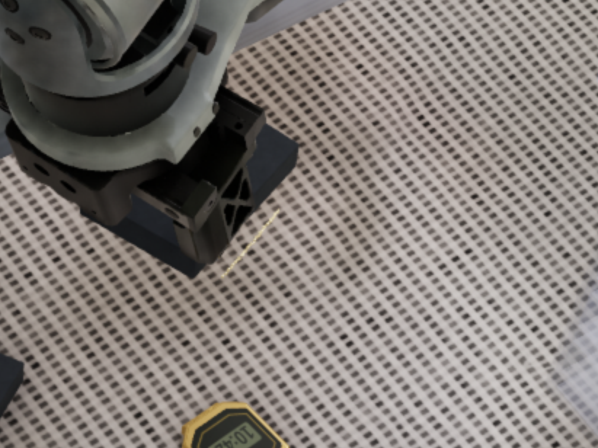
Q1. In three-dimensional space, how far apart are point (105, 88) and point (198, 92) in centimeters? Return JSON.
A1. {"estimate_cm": 4.3}

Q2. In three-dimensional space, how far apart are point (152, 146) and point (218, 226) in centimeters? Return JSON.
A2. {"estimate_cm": 6.6}

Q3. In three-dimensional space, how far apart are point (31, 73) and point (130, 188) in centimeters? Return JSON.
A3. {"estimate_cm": 6.8}

